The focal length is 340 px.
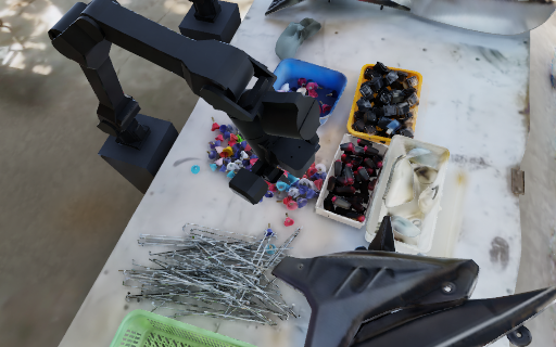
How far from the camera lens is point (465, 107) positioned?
83.1 cm

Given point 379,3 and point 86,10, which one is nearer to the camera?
point 86,10

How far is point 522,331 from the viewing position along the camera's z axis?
451 millimetres

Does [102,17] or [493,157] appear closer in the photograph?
[102,17]

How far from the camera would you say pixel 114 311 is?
0.677m

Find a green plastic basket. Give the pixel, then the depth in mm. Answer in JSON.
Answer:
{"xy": [137, 321], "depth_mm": 622}

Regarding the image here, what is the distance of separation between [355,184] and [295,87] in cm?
31.2

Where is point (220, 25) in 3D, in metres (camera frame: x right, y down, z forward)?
(-0.171, -0.445, 1.018)

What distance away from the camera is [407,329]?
50.6 centimetres

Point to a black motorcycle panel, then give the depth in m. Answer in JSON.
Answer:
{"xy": [338, 298], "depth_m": 0.558}

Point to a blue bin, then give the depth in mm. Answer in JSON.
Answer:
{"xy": [314, 72], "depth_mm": 862}

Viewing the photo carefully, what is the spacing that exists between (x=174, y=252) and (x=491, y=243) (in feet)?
2.127

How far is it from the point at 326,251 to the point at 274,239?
112 mm

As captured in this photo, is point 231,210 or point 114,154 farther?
point 114,154

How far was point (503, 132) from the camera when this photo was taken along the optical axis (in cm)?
79.4

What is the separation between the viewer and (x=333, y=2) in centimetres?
102.3

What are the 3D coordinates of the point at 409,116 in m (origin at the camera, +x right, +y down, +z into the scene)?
(0.300, -0.130, 0.771)

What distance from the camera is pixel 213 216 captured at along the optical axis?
0.755m

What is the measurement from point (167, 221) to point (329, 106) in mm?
472

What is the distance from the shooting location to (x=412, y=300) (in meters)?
0.533
